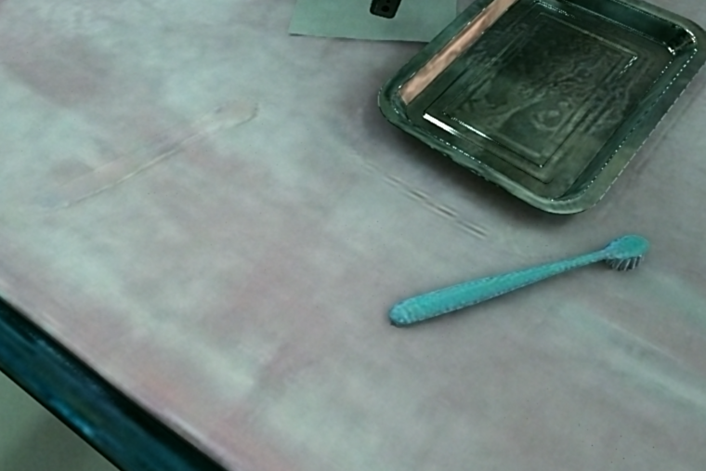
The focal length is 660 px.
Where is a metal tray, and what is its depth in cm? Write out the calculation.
Position in the image: (549, 71)
Edges: (462, 11), (640, 147)
Size in the image = sqrt((640 - 462)^2 + (147 - 11)^2) = 224 px
Physical size: about 19.1 cm
Depth = focal length * physical size / size in the image = 660 * 19.1 / 224 = 56.3 cm
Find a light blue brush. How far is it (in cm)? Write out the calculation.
Position in the image: (398, 313)
Edges: (390, 310), (648, 247)
Size in the image = sqrt((648 - 390)^2 + (310 - 247)^2) = 266 px
Physical size: about 18.1 cm
Depth = focal length * physical size / size in the image = 660 * 18.1 / 266 = 44.9 cm
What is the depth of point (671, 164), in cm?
50.2
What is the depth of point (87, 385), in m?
0.436
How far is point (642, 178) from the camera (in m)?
0.496
